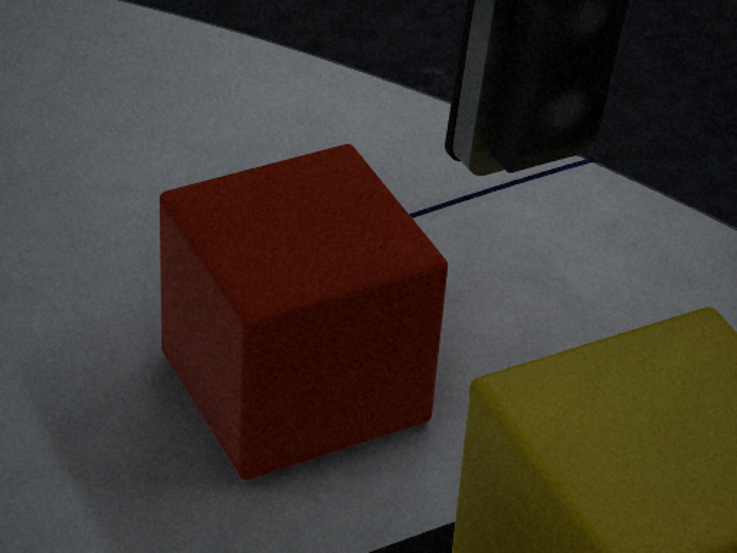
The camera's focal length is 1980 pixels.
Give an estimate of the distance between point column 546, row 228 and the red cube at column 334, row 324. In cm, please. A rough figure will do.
11
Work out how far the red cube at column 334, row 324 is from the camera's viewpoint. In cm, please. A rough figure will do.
43
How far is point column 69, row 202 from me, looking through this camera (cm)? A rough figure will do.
53
